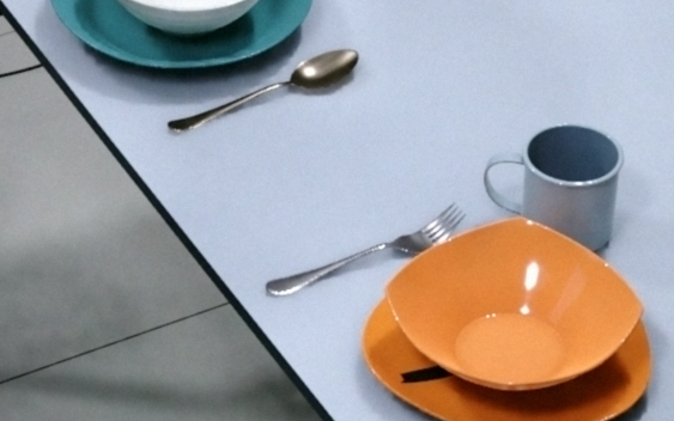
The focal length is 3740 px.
**Depth reading at the silver fork at pixel (412, 245) (m)? Round it. Number only.**
3.3

**What distance is the grey mug at pixel (572, 165) from the camera at (m)? Round it. Number only.**
3.3

**farther from camera: the orange bowl at pixel (548, 300) or the surface at (97, 276)?**
surface at (97, 276)

**Is the surface at (625, 368) in excess of 6.2 metres from the lens? (yes/no)**
No.

**Distance, the grey mug at pixel (572, 165) to the surface at (540, 325) (m)? Round it. Number only.**
0.2

**i need the depth for the surface at (522, 29)
Give it in m. Round it. Number only.**
3.5

**What's the z-distance of the surface at (639, 13) from the camera (m)? Round it. Number only.**
3.5

